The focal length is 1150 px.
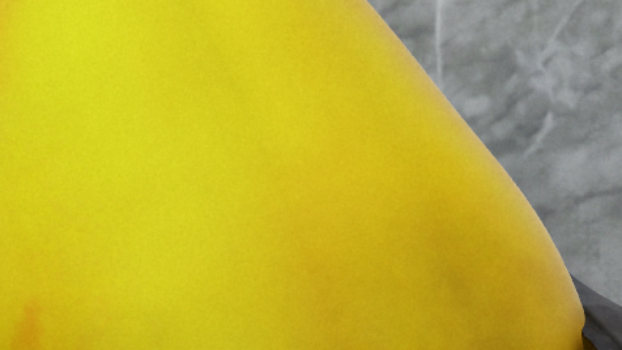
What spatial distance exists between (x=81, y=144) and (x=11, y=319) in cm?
1.8

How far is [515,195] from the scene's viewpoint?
4.85 inches

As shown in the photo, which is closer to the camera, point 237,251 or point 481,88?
point 237,251

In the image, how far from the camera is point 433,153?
11.6cm

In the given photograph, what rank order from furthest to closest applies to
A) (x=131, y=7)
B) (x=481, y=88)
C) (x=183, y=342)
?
(x=481, y=88), (x=131, y=7), (x=183, y=342)

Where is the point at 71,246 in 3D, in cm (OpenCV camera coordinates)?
(-2.2, 0.7, 10.7)

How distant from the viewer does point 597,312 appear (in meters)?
0.124

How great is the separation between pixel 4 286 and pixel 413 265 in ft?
0.128

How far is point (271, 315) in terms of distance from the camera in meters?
0.102

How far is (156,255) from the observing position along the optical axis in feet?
0.341

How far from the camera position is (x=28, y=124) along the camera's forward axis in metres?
0.116

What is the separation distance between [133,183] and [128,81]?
1.2 centimetres

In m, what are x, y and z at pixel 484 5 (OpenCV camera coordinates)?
(0.059, -0.058, 0.390)

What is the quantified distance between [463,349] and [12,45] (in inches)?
2.28

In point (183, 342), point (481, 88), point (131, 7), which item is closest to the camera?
point (183, 342)

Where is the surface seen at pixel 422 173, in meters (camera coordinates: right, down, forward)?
(0.011, 0.000, 0.113)

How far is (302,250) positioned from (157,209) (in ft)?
0.046

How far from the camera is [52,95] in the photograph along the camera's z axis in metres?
0.116

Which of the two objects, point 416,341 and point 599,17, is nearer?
point 416,341

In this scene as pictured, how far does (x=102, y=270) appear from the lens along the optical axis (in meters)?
0.105

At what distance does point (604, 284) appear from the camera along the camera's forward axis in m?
0.385

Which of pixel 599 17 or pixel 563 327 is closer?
pixel 563 327

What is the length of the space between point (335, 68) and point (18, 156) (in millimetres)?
33
